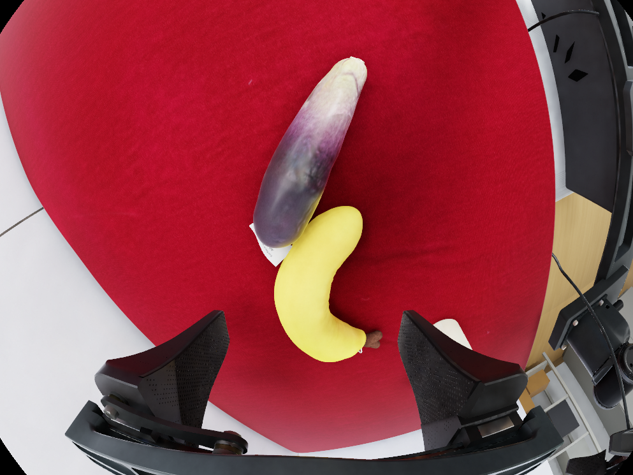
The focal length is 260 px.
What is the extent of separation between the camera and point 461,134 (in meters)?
0.19

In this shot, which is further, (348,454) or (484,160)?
(348,454)

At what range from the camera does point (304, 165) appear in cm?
15.9

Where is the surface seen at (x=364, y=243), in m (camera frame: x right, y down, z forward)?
(0.044, 0.006, 0.240)

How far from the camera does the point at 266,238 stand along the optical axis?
18.8cm

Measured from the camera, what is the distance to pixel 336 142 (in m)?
0.16

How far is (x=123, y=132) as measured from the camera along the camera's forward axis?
0.18 metres

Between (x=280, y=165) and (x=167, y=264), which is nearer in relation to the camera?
(x=280, y=165)

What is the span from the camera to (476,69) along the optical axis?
0.16 metres

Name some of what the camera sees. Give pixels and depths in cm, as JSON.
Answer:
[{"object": "eggplant", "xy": [313, 157], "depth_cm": 15.8}, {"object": "yellow plush banana", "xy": [305, 319], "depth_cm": 21.8}]

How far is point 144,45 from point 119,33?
1.55 inches

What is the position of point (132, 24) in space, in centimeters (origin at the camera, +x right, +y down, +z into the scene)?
(-16.7, -19.1, 13.7)

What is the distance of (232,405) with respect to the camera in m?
0.40

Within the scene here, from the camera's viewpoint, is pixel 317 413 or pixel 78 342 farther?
pixel 317 413

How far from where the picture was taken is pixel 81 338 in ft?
0.75

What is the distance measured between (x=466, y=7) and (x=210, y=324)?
0.975ft

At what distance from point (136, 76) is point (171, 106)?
5.2 cm

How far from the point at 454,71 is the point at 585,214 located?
1.81m
